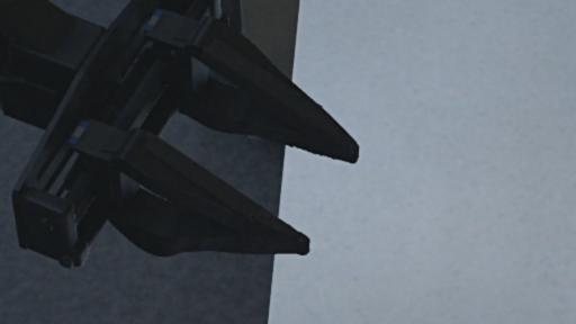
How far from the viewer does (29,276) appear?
97.58 inches

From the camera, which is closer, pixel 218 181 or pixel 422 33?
pixel 218 181

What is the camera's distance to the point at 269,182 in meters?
2.550

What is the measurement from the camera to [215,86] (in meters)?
0.991

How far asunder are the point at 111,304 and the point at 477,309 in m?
1.096

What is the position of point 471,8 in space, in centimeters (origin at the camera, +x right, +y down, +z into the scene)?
(13.1, -10.9, 156.1)

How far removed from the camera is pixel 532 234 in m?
1.440

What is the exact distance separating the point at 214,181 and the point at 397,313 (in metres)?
0.502

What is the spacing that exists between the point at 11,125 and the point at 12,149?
3.6 cm

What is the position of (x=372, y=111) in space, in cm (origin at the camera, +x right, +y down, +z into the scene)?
(5.8, -3.4, 150.6)

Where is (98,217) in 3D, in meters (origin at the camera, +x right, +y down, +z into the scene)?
(-0.081, 0.024, 0.941)

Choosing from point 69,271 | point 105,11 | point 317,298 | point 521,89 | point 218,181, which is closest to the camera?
point 218,181

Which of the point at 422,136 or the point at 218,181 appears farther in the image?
the point at 422,136

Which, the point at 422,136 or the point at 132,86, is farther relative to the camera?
the point at 422,136

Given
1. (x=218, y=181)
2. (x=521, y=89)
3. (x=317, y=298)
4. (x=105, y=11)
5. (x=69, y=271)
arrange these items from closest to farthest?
1. (x=218, y=181)
2. (x=317, y=298)
3. (x=521, y=89)
4. (x=69, y=271)
5. (x=105, y=11)

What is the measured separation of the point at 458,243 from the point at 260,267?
1052mm

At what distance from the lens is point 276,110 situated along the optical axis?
959 mm

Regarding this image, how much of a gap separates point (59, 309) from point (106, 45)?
1531 mm

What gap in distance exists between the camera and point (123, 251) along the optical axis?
249.6cm

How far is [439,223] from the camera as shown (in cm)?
144.8

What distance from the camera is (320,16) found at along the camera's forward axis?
156.0 centimetres

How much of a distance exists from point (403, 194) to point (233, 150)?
3.697ft

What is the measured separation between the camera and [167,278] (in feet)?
8.109
